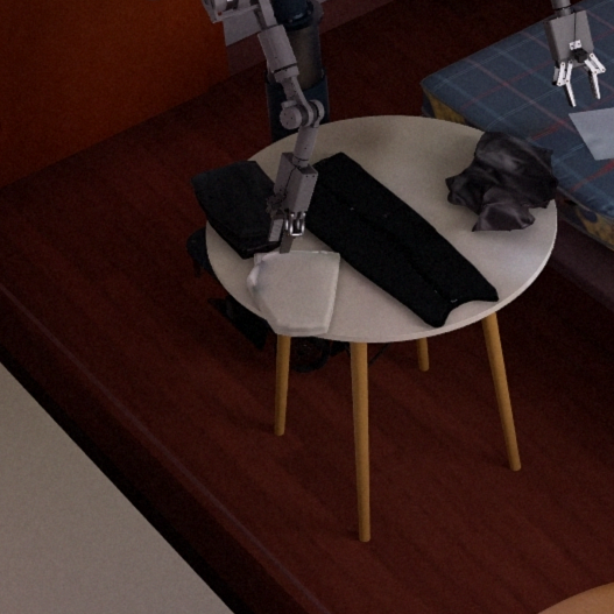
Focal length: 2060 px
camera to the grey shirt at <499, 204> distance pls
a) 1512 centimetres b) 843 centimetres c) 470 centimetres d) 262 centimetres
Answer:
c
depth of the spot at pixel <254, 175>
a) 282 centimetres b) 478 centimetres c) 167 centimetres d) 809 centimetres
Answer:
b
Is the spot at pixel <186, 20> at a shallower depth than the spot at pixel <591, 49>?
a) No b) Yes
Answer:
a
Less than 1000 centimetres between the lens and the spot at pixel <280, 27>?
a) No b) Yes
Answer:
b
Compute the depth of the spot at pixel <260, 210> in camera coordinates.
a) 97 centimetres b) 213 centimetres c) 467 centimetres d) 44 centimetres
Answer:
c
How much distance separates the camera from the spot at pixel <282, 176>?
a) 442 centimetres b) 176 centimetres c) 278 centimetres
Answer:
a
